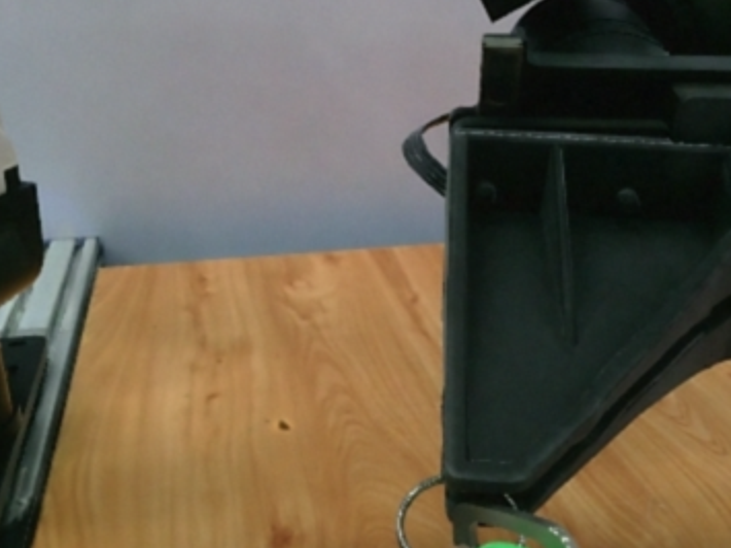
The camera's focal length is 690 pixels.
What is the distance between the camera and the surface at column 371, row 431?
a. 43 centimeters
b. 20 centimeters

a

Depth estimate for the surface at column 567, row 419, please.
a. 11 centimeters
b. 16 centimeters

a

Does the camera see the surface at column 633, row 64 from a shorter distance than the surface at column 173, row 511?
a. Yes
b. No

a

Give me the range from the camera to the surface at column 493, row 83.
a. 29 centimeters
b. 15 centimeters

b

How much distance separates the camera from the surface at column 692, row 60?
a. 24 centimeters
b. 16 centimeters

b

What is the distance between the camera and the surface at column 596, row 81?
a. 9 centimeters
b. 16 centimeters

b

